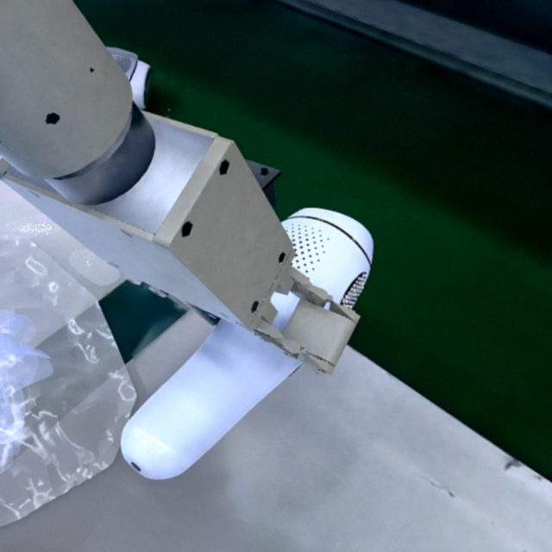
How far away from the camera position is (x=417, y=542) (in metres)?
0.355

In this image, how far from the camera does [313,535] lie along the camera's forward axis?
1.174 ft

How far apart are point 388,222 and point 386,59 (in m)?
0.290

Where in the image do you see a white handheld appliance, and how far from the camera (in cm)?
(181, 415), 29.9 cm

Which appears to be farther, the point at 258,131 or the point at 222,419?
the point at 258,131

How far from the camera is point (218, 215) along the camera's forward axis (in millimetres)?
193

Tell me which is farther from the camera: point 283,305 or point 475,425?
point 475,425

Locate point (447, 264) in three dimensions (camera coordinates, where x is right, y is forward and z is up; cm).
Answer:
(15.0, 52.7, 1.0)

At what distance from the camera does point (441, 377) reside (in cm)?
45.3

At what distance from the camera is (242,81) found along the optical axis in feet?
2.354

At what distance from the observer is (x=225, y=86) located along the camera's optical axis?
710 mm

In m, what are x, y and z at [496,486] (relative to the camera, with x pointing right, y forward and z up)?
(0.139, 0.377, -0.132)

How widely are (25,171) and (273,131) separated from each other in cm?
50.4

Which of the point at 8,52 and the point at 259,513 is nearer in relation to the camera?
the point at 8,52

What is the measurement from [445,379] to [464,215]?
185 mm

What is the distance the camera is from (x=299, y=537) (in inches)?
14.05

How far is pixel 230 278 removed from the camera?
214mm
